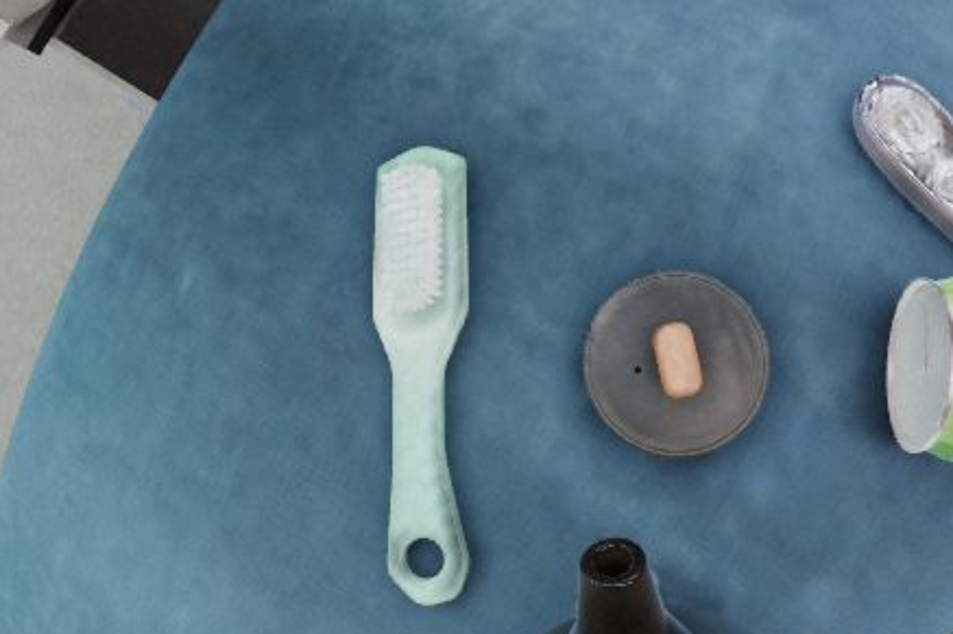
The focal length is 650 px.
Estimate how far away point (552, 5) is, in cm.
22.0
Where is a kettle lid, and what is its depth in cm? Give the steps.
Pixel: (668, 391)
Edges: (676, 270), (676, 457)
Apparent size = 457 − 270 = 187 px
Actual size ≈ 5.8 cm
Distance = focal length × actual size ÷ apparent size = 650 × 5.8 ÷ 187 = 20.2 cm
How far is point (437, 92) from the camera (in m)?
0.231
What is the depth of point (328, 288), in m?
0.238
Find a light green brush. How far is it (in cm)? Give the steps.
Pixel: (428, 299)
Edges: (420, 148), (420, 602)
Apparent size = 602 − 148 = 454 px
Actual size ≈ 16.5 cm
Distance = focal length × actual size ÷ apparent size = 650 × 16.5 ÷ 454 = 23.6 cm
